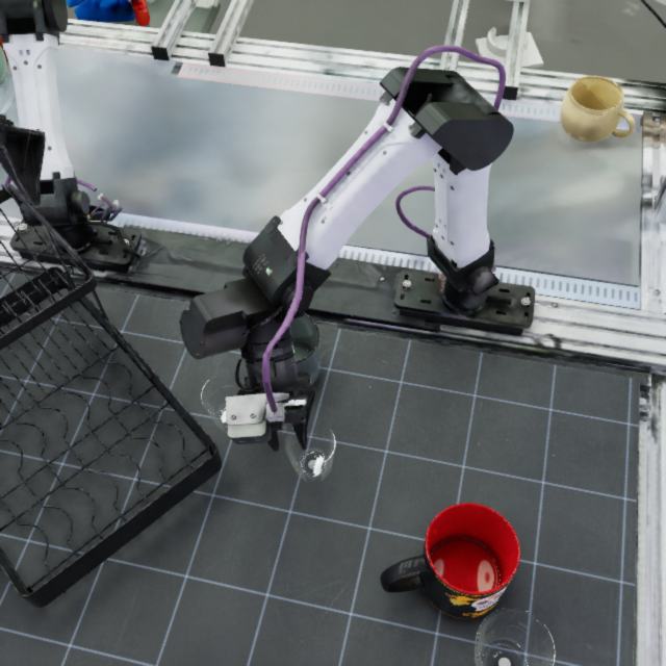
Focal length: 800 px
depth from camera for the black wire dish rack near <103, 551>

965 millimeters.

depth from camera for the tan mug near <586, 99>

1389 millimeters.

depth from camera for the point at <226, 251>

1269 millimeters.

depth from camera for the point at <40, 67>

1094 millimeters.

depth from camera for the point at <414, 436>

1088 millimeters.

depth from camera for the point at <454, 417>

1101 millimeters.

